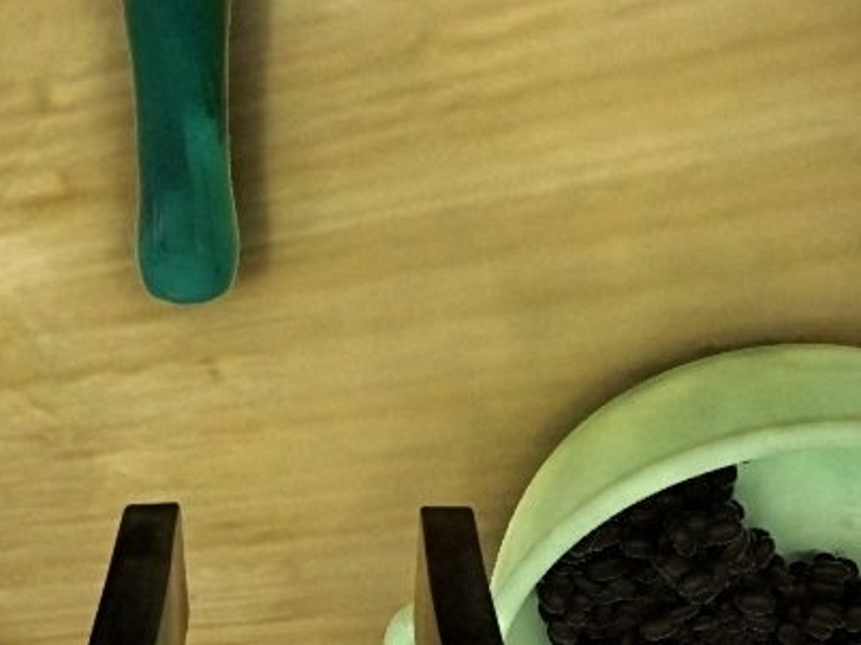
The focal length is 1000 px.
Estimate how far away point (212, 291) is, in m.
0.24
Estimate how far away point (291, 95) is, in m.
0.23
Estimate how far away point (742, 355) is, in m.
0.23
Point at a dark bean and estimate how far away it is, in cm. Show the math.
Position in the image: (819, 601)
Edge pixels: (818, 553), (818, 638)
Apparent size = 638 − 553 = 85 px
Physical size ≈ 2.2 cm
Depth = focal length × physical size ÷ apparent size = 1000 × 2.2 ÷ 85 = 25.9 cm
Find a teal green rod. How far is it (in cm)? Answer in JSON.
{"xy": [176, 16], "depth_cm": 20.5}
